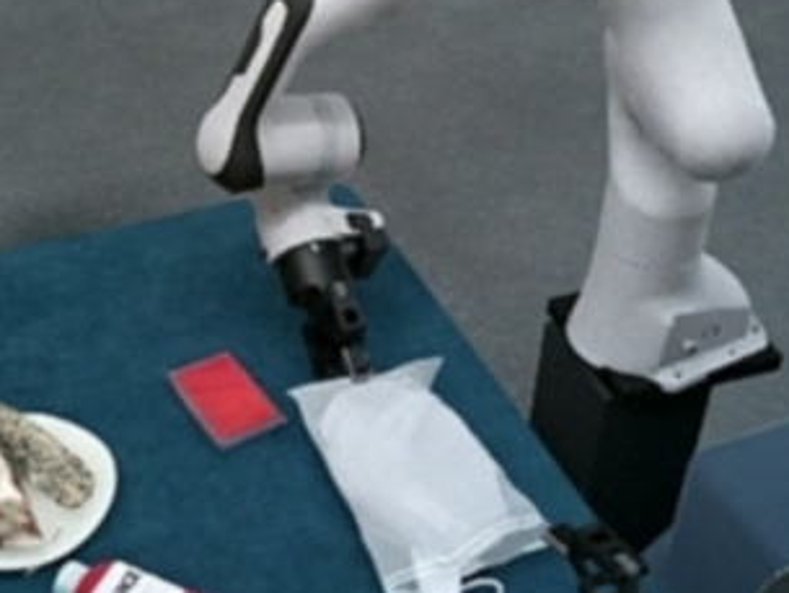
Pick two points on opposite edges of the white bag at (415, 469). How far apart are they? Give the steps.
True size ≈ 14.2 cm
Edge pixels: (349, 502), (475, 440)
Apparent size = √((475 − 349)² + (502 − 440)²) = 140 px
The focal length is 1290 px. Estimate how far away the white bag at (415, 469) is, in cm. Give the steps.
Distance = focal length × true size / apparent size = 1290 × 14.2 / 140 = 130.8 cm
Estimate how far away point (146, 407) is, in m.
1.411
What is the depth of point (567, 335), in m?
1.485
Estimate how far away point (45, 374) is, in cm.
145.7
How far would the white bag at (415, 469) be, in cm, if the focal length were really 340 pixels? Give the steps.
Distance = focal length × true size / apparent size = 340 × 14.2 / 140 = 34.5 cm
